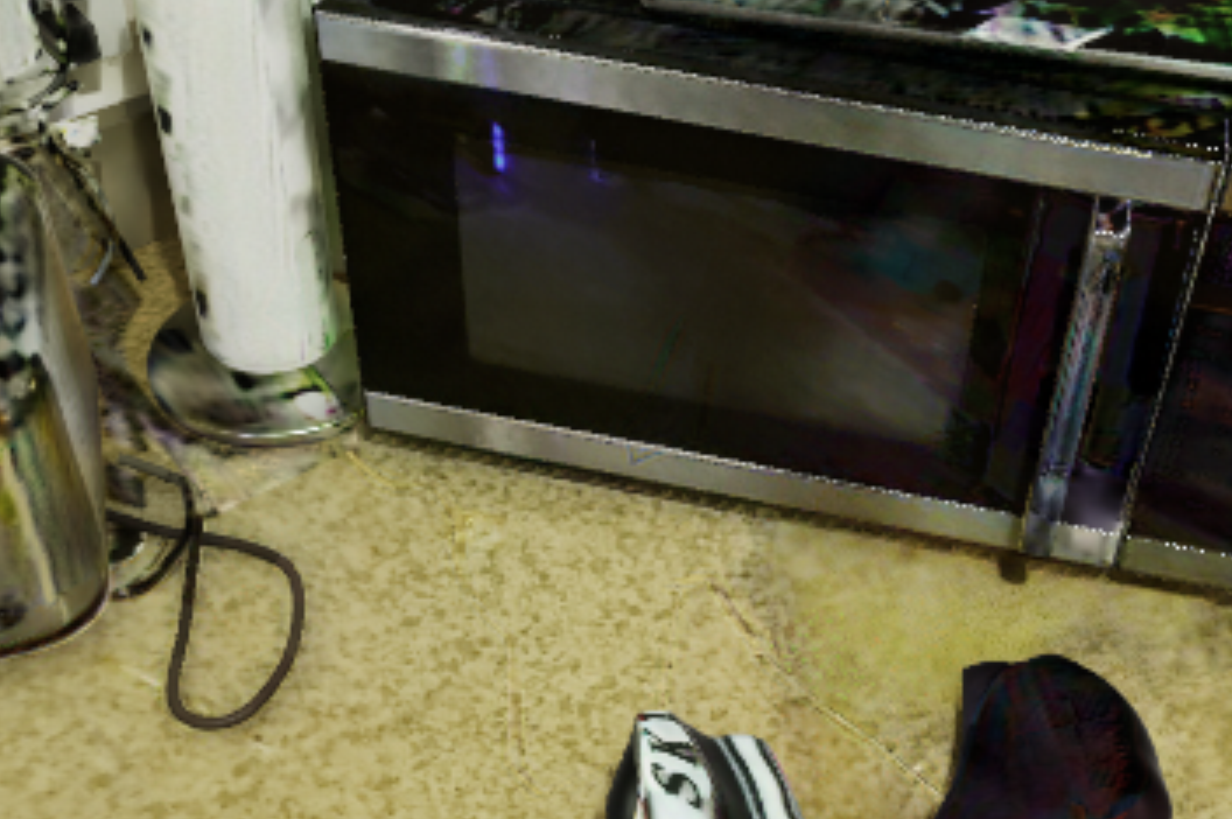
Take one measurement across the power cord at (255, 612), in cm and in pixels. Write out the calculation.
True span ~ 6.4 cm
Edge pixels: (182, 603), (303, 618)
Span in pixels = sqrt((303 - 182)**2 + (618 - 603)**2) = 122 px
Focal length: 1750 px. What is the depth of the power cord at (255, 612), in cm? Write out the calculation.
Depth = focal length * true span / span in pixels = 1750 * 6.4 / 122 = 91.8 cm
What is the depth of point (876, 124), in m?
0.802
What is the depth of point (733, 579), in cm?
96.5
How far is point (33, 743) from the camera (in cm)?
85.4
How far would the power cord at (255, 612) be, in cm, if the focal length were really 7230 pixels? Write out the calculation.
Depth = focal length * true span / span in pixels = 7230 * 6.4 / 122 = 379.3 cm
